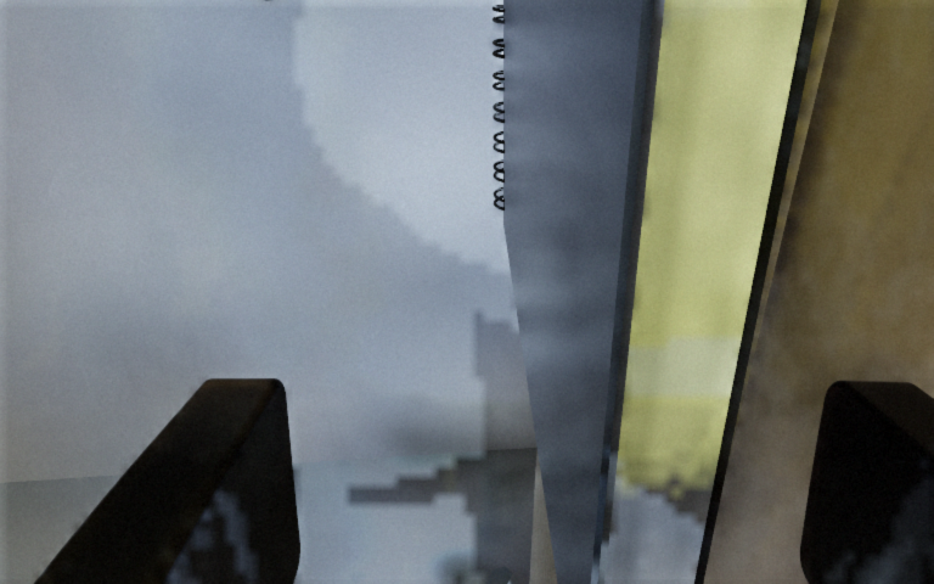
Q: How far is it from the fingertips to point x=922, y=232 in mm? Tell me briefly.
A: From the end effector fingertips to point x=922, y=232 it is 46mm.
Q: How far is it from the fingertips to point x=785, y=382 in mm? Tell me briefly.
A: From the end effector fingertips to point x=785, y=382 it is 34mm.
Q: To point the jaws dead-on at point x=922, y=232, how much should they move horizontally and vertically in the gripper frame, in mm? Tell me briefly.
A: The gripper should go 40mm to the right and 21mm up.
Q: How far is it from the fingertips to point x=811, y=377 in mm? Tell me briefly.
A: From the end effector fingertips to point x=811, y=377 it is 36mm.
